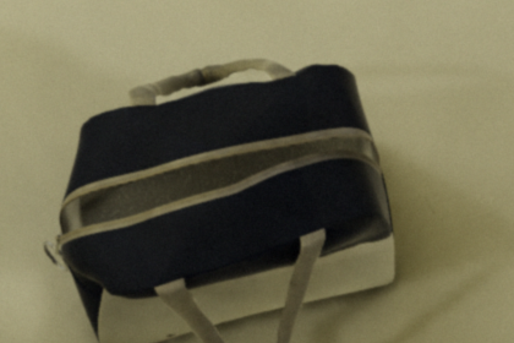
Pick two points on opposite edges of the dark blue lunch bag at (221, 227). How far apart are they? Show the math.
Physical size ≈ 23.6 cm
Opposite edges: (69, 271), (384, 181)
Size in pixels = sqrt((384 - 69)^2 + (271 - 181)^2) = 328 px
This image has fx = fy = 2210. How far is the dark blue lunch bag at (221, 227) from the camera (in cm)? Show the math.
Distance from the camera = focal length * physical size / size in pixels = 2210 * 23.6 / 328 = 159.0 cm
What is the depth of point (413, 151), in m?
1.794
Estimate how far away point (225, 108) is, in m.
1.572
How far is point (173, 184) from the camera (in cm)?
176.1
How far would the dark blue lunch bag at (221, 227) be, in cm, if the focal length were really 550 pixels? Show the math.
Distance from the camera = focal length * physical size / size in pixels = 550 * 23.6 / 328 = 39.6 cm
